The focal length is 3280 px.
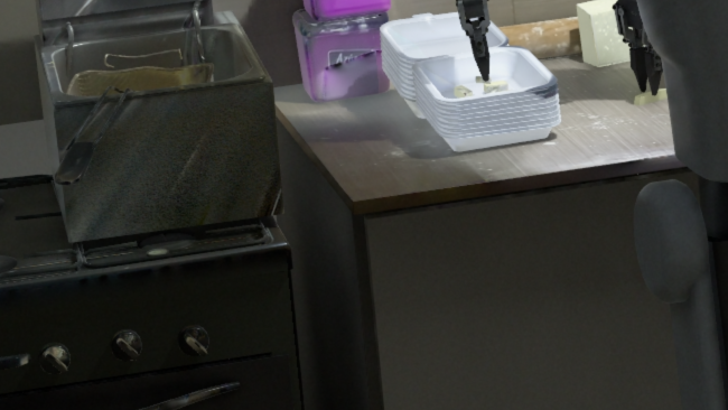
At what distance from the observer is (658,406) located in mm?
4175

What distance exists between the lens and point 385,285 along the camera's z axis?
4055mm

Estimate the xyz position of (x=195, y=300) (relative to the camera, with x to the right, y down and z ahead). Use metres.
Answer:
(-0.205, 0.116, 3.987)

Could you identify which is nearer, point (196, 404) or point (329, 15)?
point (196, 404)

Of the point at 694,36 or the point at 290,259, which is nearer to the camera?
the point at 694,36

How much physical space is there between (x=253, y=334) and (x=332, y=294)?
0.893 ft

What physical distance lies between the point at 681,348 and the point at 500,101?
1.529ft

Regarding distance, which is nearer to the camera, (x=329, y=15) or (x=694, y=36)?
(x=694, y=36)

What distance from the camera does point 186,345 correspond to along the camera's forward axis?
398.4 centimetres

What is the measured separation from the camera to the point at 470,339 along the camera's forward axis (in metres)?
4.097

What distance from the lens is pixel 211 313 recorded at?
399.5 cm

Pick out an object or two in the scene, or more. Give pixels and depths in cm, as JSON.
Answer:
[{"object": "purple container", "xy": [323, 81], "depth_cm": 445.7}, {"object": "wire fryer basket", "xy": [151, 80], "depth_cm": 426.1}]

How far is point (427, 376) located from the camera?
4.098 m

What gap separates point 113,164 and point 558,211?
55.4 centimetres

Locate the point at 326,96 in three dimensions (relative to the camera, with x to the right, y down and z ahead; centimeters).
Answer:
(-5.1, -14.7, 446.5)

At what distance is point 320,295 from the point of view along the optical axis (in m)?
4.354

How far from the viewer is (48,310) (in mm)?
3951

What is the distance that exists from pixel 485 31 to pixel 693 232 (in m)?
0.534
